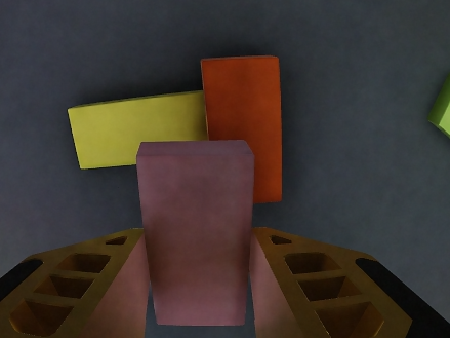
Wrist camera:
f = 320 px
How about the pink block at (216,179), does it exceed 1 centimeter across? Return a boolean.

True

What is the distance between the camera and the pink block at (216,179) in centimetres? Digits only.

8.3

